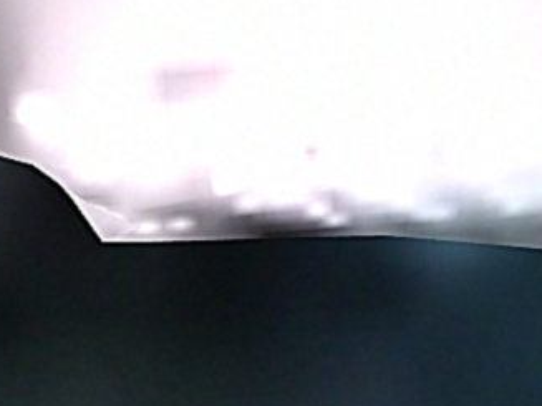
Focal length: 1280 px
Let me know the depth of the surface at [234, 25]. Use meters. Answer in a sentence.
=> From where the picture was taken, the surface at [234, 25] is about 0.254 meters away.
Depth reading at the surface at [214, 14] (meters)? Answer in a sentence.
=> In camera coordinates, the surface at [214, 14] has a depth of 0.253 meters.
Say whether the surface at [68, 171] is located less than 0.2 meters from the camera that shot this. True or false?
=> false
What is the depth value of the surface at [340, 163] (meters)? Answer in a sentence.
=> The distance from the camera to the surface at [340, 163] is 0.264 meters.
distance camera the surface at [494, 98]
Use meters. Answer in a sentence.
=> In this image, the depth of the surface at [494, 98] is roughly 0.264 meters.
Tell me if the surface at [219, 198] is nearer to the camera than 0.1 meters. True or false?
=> false
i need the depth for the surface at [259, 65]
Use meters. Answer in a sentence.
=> The camera is separated from the surface at [259, 65] by 0.257 meters.
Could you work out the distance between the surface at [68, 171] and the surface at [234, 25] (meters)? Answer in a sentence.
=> The surface at [234, 25] lies at a distance from the surface at [68, 171] of about 0.045 meters.
